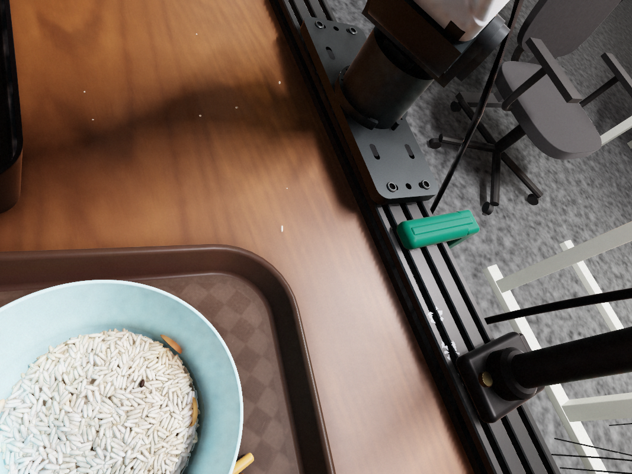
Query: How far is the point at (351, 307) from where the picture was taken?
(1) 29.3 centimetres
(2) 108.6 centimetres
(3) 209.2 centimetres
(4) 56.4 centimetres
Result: 1
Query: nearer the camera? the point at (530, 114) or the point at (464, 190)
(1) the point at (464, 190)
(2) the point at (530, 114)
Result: 2
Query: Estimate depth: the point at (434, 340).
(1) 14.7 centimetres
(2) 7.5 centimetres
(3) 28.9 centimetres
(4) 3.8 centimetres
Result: 3
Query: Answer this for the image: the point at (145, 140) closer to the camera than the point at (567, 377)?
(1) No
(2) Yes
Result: 1
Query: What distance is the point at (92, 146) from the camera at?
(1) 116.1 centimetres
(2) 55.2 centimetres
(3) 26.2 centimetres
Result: 3
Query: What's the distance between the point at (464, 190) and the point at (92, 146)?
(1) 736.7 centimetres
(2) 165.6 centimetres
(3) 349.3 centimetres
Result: 2
